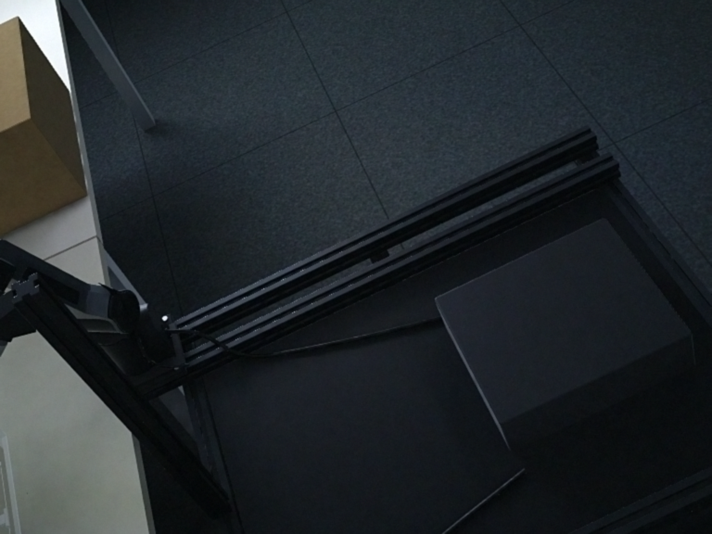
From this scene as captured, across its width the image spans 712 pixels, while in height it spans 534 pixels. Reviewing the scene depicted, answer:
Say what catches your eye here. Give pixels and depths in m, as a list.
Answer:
- black cable (256, 357): 1.526 m

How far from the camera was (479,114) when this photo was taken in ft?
9.30

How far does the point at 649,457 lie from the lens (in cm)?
123.9

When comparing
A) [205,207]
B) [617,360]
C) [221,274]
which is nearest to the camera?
[617,360]

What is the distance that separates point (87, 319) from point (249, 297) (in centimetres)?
25.7

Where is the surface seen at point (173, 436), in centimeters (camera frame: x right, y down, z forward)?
(-22.6, 21.0, 127.0)

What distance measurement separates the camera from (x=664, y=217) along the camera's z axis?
2.41 metres

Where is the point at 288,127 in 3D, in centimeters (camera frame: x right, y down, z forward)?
(-20.1, -41.7, 305.9)

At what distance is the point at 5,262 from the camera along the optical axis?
4.016 feet

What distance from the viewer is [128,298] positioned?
145.0 centimetres

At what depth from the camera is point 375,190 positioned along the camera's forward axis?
2.77 m

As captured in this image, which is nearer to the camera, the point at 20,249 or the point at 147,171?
the point at 20,249

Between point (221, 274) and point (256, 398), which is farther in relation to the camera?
point (221, 274)

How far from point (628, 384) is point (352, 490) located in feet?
1.24

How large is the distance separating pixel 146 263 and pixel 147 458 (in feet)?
2.11

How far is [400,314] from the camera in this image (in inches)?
59.02

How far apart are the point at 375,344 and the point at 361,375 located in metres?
0.05

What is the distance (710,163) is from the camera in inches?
97.22
